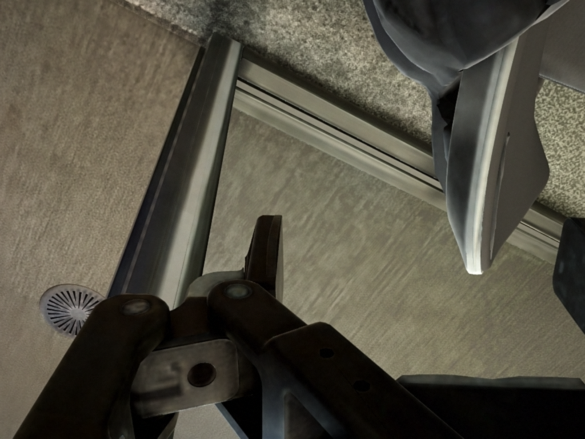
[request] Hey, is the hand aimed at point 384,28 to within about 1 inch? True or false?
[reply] false
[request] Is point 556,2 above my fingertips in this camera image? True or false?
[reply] true
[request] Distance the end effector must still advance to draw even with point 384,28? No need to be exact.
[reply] 3 inches
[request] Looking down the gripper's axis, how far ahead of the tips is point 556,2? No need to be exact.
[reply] 1 inch
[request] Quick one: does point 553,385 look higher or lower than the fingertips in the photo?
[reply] lower
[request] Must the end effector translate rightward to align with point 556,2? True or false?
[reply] true
